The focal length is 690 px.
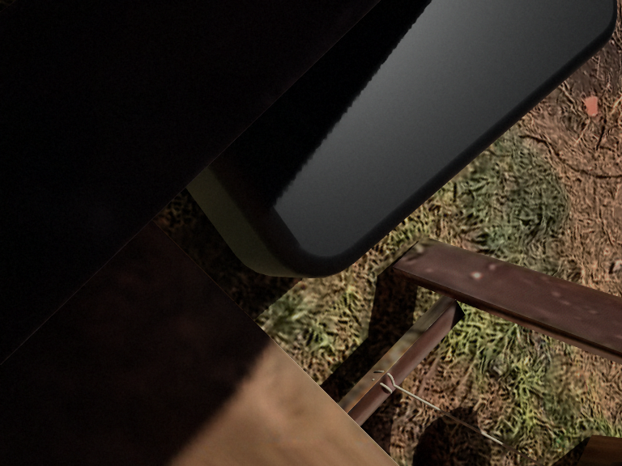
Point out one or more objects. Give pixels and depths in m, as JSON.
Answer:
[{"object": "brown sawhorse", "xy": [479, 275], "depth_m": 0.947}]

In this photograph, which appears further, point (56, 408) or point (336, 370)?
point (336, 370)

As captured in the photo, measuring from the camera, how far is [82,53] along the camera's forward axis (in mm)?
181

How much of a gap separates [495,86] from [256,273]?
409 mm

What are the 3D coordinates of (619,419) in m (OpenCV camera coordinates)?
(0.569, 0.344, 1.264)

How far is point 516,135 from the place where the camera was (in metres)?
1.166

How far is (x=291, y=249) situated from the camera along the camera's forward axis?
0.729 m

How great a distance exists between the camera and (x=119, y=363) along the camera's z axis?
0.250 meters

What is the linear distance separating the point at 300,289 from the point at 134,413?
0.757 metres

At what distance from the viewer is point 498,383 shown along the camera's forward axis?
3.760 ft

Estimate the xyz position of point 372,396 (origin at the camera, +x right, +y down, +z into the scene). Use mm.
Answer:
(80, 211, 889)

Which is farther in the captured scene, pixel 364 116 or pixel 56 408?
pixel 364 116

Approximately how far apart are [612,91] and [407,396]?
2.240 ft

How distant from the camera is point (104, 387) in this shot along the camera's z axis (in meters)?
0.247

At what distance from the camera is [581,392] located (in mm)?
1225

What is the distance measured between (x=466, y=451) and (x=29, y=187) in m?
1.061

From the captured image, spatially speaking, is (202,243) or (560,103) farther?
(560,103)

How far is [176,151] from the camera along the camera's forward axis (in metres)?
0.190
